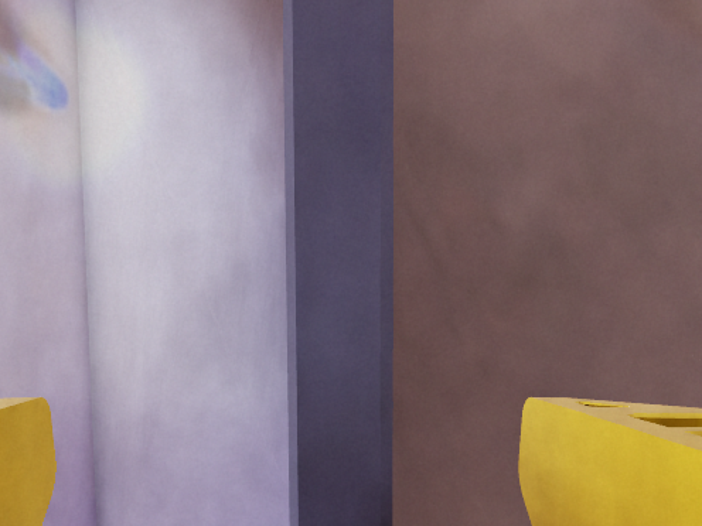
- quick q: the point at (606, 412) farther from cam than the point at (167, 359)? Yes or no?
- No.
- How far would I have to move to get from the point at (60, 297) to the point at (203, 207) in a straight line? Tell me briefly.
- Close to 7.9 cm.
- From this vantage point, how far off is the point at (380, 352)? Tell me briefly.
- It's about 10.0 cm away.
